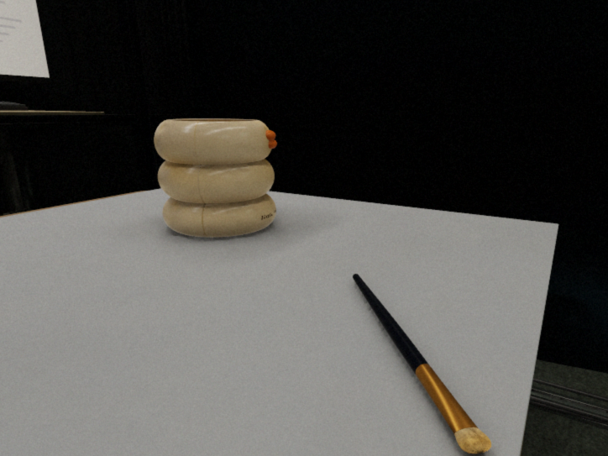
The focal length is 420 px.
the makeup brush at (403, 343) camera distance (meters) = 0.187
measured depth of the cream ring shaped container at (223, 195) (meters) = 0.361
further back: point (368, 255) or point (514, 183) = point (514, 183)
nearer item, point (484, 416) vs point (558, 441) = point (484, 416)
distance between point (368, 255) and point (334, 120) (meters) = 1.163
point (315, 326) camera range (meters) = 0.218
